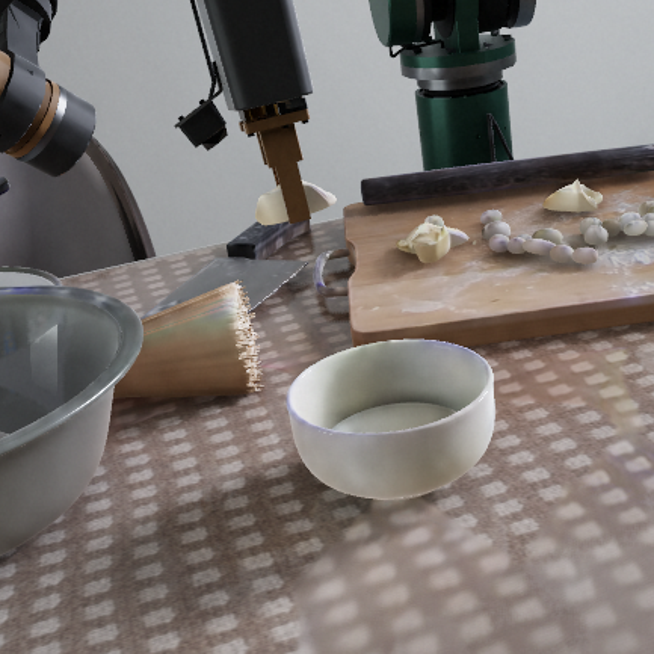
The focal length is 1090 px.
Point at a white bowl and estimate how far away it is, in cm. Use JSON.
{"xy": [339, 404], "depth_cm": 61.1}
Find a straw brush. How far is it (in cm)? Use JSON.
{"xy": [213, 322], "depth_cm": 67.9}
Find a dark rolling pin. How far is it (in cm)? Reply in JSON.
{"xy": [396, 192], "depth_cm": 95.4}
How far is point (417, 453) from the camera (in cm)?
52.3
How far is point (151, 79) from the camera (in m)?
2.17
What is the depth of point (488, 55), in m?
1.12
